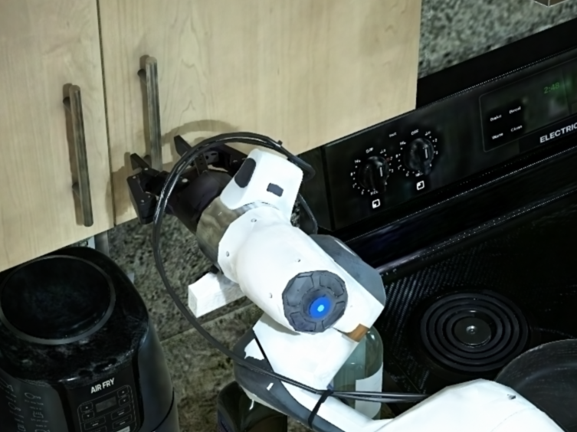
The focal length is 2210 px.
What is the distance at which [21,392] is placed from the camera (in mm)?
2739

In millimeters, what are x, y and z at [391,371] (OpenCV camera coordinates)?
(143, 216, 3073)

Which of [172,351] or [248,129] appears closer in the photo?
[248,129]

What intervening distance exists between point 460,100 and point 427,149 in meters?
0.087

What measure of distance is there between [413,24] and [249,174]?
0.401 meters

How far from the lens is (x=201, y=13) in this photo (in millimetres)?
2382

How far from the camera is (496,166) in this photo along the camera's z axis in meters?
3.223

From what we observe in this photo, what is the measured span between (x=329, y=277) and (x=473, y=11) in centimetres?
99.1

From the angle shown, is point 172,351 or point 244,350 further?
point 172,351

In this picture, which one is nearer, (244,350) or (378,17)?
(244,350)

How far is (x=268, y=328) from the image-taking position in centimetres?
227.3

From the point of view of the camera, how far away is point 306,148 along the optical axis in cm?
261.4

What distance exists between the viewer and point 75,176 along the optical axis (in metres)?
2.442

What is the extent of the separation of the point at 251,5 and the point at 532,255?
0.960 meters

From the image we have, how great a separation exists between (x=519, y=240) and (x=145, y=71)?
1.022 meters

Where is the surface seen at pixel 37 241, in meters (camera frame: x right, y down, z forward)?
(-0.282, 0.029, 2.477)

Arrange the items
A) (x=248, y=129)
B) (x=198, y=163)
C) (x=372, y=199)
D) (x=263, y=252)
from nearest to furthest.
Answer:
(x=263, y=252), (x=198, y=163), (x=248, y=129), (x=372, y=199)

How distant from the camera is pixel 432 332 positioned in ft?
10.228

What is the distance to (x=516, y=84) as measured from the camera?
3106 millimetres

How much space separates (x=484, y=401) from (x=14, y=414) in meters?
0.832

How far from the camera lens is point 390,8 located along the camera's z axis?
253.1cm

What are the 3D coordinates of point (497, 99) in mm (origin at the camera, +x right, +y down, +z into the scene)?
(294, -163, 3102)

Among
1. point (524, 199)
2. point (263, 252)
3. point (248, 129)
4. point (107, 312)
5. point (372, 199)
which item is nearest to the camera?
point (263, 252)
